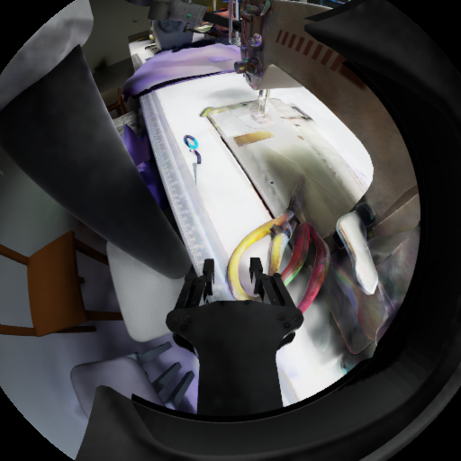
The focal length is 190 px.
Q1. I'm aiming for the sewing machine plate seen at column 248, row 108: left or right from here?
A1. The answer is right.

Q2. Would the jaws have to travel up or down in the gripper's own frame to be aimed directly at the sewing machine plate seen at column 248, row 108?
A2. Move the gripper up.

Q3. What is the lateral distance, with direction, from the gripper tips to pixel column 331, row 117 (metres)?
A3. Something like 0.234 m to the right.

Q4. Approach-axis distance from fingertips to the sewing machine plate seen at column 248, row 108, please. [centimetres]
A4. Something like 27.1 cm.

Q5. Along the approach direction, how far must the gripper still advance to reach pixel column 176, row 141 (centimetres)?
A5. Something like 19.0 cm.

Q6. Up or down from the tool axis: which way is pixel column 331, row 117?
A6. Go up.

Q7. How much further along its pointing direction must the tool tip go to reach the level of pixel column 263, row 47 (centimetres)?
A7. Around 10.7 cm forward.

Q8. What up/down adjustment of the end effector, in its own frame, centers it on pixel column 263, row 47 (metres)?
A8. You'd move 0.228 m up.

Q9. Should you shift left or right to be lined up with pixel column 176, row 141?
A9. Looks like left.

